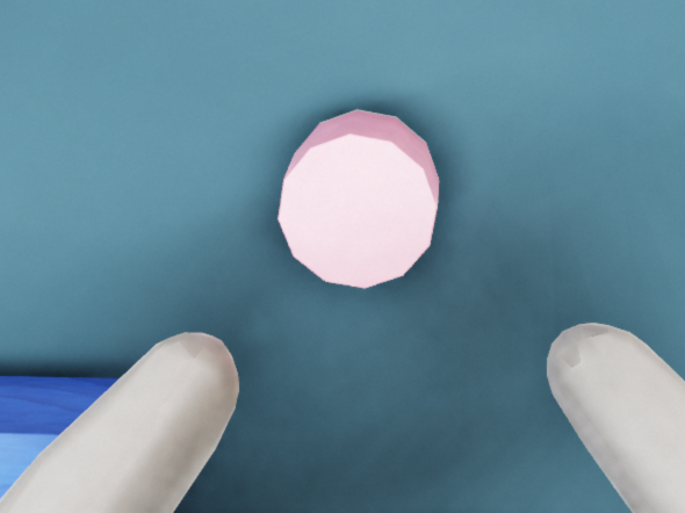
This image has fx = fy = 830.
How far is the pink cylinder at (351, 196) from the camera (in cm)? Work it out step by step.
Real span ≈ 2.4 cm
Endpoints: (283, 184), (436, 212)
Span in pixels = √((436 − 283)² + (212 − 184)²) = 156 px
Distance = focal length × real span / span in pixels = 830 × 2.4 / 156 = 12.8 cm
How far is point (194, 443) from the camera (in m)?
0.102
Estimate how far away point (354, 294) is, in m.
0.156
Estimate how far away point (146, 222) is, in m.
0.152
